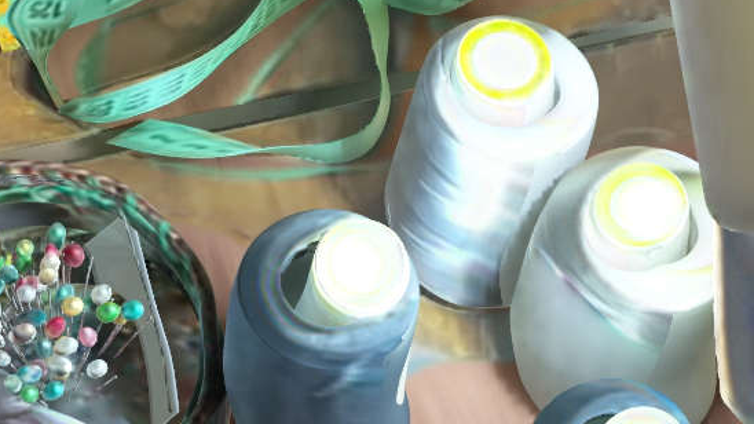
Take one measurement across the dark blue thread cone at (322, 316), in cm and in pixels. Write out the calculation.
Actual size ≈ 5.4 cm
Edges: (227, 316), (417, 316)
Apparent size = 417 - 227 = 190 px
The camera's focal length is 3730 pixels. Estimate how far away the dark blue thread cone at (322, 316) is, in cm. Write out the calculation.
Distance from the camera = focal length × actual size / apparent size = 3730 × 5.4 / 190 = 106.0 cm
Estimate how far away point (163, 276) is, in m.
1.130
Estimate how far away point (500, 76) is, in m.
1.052
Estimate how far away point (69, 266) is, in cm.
110.3
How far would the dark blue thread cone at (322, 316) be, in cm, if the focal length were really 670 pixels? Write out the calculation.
Distance from the camera = focal length × actual size / apparent size = 670 × 5.4 / 190 = 19.0 cm
